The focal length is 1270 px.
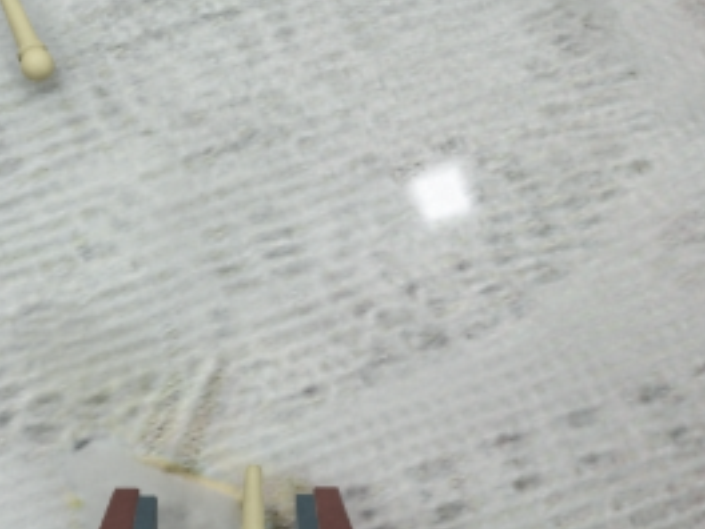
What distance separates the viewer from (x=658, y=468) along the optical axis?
253 mm

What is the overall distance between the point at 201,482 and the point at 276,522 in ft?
0.054

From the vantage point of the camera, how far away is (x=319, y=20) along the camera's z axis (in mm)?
280

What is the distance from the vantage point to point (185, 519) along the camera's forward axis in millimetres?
241

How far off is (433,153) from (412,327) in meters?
0.039

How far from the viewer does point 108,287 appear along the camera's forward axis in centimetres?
25.5

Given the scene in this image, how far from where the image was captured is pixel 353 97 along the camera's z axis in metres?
0.274

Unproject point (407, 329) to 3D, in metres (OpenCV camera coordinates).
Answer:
(0.011, 0.013, 0.258)

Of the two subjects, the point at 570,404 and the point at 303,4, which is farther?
the point at 303,4

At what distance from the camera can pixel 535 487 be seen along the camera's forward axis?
250 mm

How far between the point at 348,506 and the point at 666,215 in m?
0.091

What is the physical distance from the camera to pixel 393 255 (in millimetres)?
263

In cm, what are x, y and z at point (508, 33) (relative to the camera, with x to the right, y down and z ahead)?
(3.4, -5.0, 28.3)

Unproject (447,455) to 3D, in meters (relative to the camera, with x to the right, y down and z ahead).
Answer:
(0.019, 0.038, 0.250)

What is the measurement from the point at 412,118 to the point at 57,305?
8.5cm

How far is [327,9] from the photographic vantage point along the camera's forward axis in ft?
0.922

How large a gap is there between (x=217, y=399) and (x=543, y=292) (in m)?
0.070

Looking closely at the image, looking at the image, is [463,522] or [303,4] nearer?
[463,522]

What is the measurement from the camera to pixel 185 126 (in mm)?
269

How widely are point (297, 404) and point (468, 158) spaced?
2.55 inches
